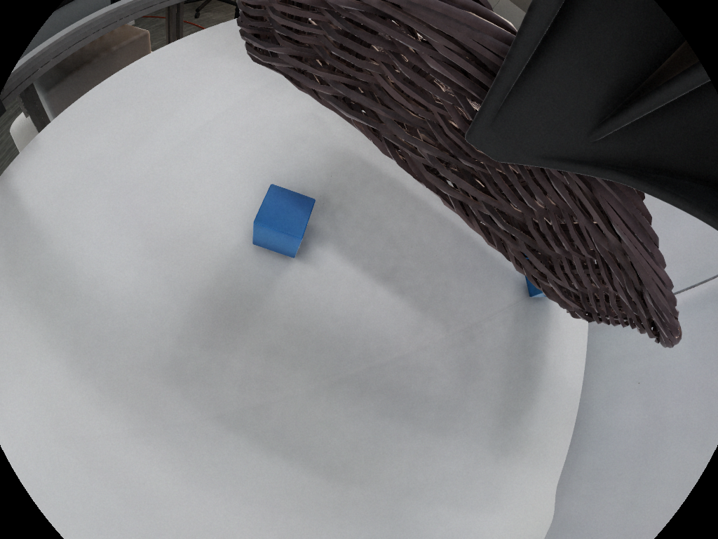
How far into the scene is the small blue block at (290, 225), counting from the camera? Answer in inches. 5.8
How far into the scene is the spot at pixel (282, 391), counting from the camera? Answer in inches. 5.6
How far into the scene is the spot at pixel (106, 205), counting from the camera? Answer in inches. 5.2
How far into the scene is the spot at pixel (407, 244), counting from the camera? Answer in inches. 8.3
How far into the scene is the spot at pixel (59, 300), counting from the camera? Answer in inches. 4.0
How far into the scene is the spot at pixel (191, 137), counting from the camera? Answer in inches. 6.8
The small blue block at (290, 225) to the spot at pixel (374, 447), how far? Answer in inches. 5.7
